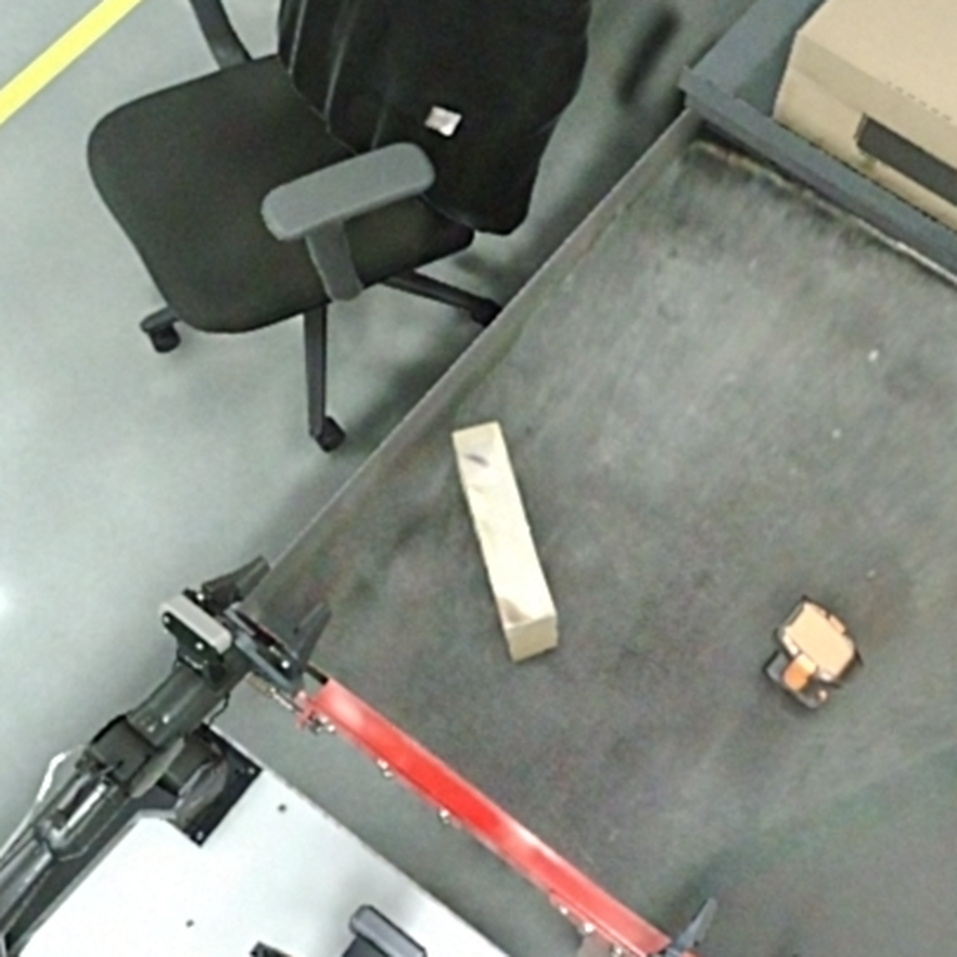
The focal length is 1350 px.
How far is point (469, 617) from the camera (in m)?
1.570
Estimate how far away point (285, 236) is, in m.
1.918
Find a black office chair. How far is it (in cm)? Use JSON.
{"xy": [349, 137], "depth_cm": 217.2}
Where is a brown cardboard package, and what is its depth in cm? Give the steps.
Position in the image: (525, 633)
Endpoints: (473, 428), (539, 653)
Span in pixels = sqrt((539 - 473)^2 + (653 - 428)^2) = 234 px
True span ≈ 26.8 cm
Depth = focal length * true span / span in pixels = 1350 * 26.8 / 234 = 154.6 cm
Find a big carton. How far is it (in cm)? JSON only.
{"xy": [939, 88], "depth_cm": 164.7}
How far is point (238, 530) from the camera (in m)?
2.431
